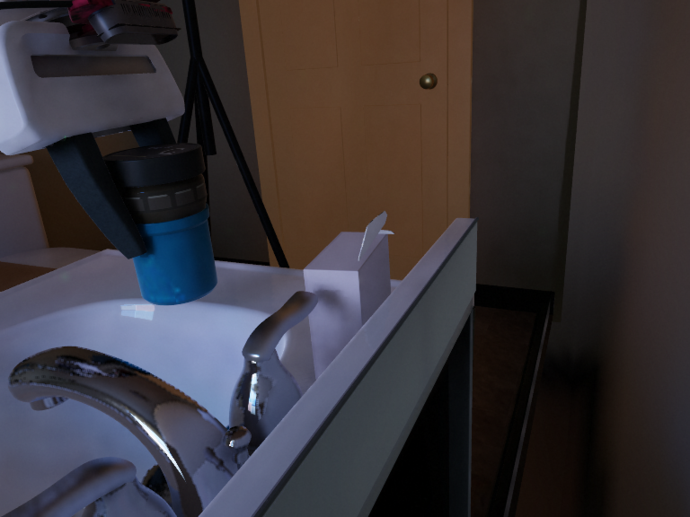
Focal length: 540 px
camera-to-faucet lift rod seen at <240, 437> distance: 0.24 metres
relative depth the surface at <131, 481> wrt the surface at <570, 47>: -1.60 metres
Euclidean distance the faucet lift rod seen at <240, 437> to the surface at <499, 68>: 1.93 metres
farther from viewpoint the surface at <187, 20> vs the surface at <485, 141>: the surface at <485, 141>
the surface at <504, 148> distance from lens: 2.00 metres
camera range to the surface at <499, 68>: 1.92 metres
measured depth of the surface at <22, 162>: 1.91 metres
